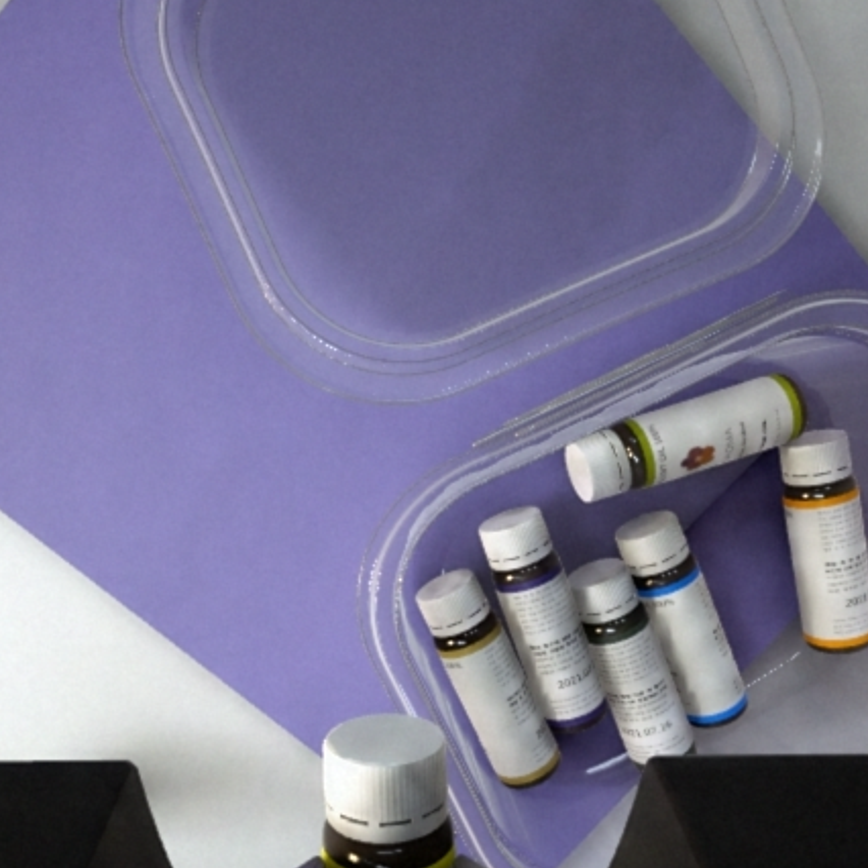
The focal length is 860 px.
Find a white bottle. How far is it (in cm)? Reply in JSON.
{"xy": [687, 606], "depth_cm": 29.1}
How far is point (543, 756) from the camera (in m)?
0.296
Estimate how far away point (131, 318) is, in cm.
26.8
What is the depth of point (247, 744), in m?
0.307
